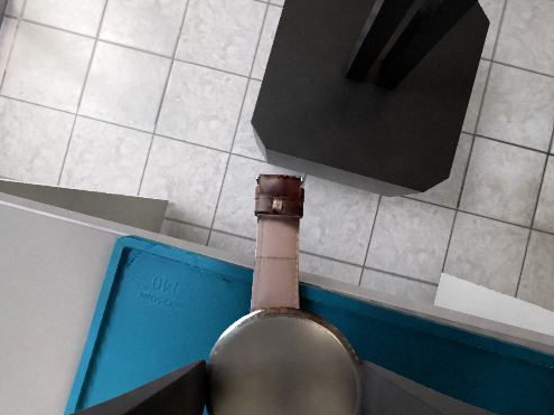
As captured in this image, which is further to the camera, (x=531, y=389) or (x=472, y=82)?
(x=472, y=82)

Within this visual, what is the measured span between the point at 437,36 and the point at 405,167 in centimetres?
31.2

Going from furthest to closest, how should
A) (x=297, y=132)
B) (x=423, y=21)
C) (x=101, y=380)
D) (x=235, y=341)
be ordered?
(x=297, y=132) > (x=423, y=21) > (x=101, y=380) > (x=235, y=341)

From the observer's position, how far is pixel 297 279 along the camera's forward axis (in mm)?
110

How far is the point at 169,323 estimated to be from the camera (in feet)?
0.375

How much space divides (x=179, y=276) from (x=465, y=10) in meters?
0.621

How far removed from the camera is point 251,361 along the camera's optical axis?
6.8cm

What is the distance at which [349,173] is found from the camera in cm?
70.3

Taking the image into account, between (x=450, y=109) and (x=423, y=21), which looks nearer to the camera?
(x=423, y=21)

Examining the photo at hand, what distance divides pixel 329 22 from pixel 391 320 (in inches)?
32.96

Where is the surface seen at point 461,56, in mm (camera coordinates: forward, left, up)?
(690, -547, 447)

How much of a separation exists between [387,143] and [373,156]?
0.056 meters

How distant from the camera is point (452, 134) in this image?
2.242ft

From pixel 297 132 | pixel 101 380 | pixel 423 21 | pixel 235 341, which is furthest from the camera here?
pixel 297 132

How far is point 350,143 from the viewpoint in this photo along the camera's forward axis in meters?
0.681

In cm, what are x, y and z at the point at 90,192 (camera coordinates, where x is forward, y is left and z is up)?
(53.4, 42.6, 3.3)

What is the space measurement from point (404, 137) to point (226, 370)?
2.529 feet

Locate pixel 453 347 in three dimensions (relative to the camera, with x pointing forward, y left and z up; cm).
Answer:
(11.5, -8.9, -7.0)

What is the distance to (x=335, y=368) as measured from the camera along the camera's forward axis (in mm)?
67

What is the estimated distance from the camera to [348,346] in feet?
0.223

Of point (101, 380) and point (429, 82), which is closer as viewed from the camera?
point (101, 380)

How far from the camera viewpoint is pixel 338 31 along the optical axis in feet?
2.262

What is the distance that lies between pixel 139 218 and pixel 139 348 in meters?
0.743
